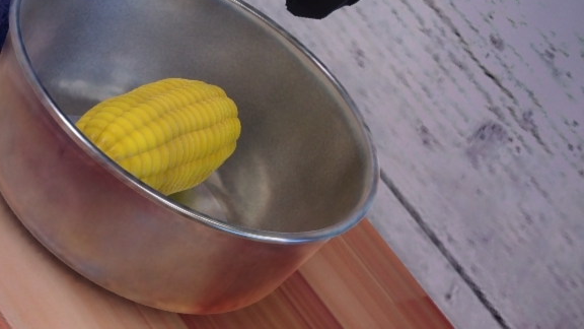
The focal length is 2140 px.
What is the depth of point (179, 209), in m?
0.549
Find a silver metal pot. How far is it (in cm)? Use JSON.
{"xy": [47, 81], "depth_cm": 63.6}
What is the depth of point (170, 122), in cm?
58.6
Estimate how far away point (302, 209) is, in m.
0.634
